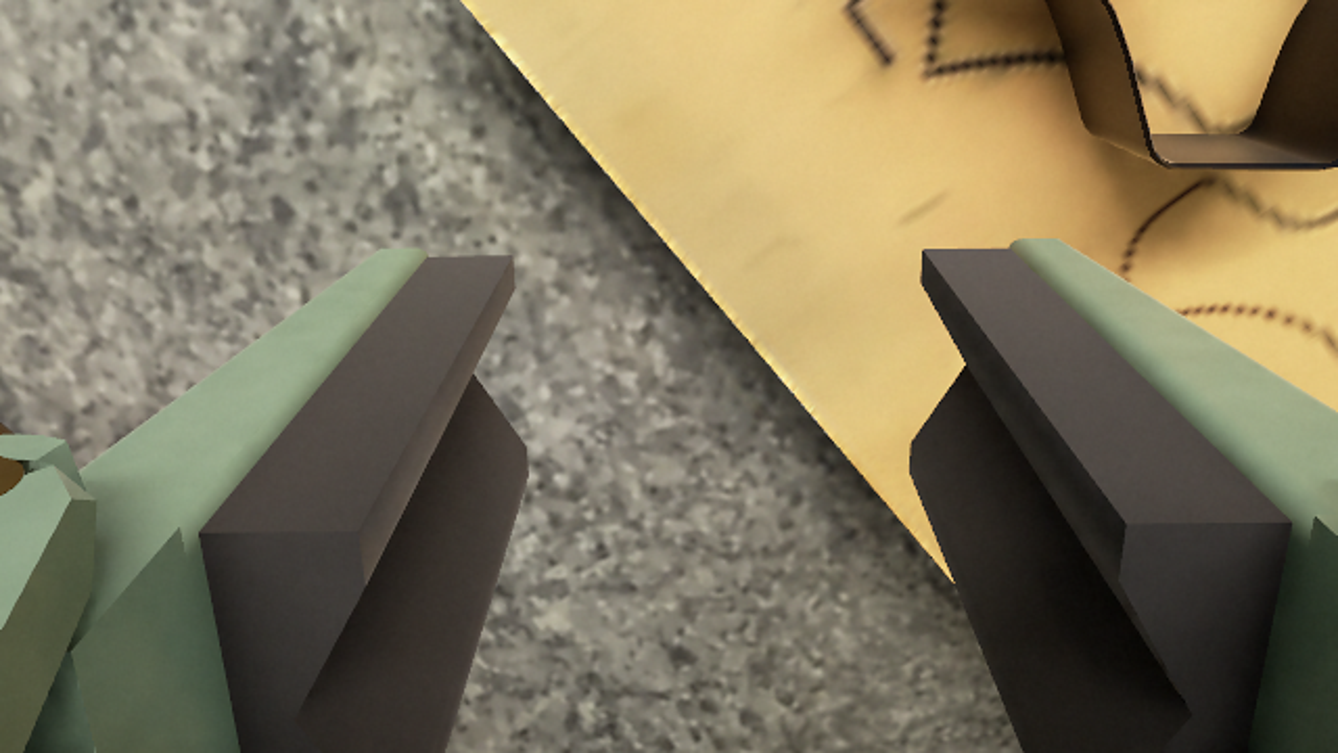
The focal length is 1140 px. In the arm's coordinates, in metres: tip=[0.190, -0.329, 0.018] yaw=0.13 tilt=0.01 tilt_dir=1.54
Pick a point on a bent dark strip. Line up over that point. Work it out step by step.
Bent dark strip: pixel (1299, 107)
Where the gripper would land: (708, 234)
Gap right in the image ≈ 0.070 m
Gap up in the image ≈ 0.016 m
Image right, in the arm's axes = (cos(yaw), sin(yaw)) = (cos(0.13), sin(0.13)) = (0.992, 0.130)
Image up, in the arm's axes = (-sin(yaw), cos(yaw)) = (-0.130, 0.992)
Move = gap right * image right + gap up * image up = 0.070 * (0.992, 0.130) + 0.016 * (-0.130, 0.992) = (0.067, 0.025) m
New position = tip + move = (0.190, -0.329) + (0.067, 0.025) = (0.257, -0.304) m
Length of the move = sqrt(0.067^2 + 0.025^2) = 0.072 m
Already lined up (within 0.02 m)? 0.072 >= 0.02, so no
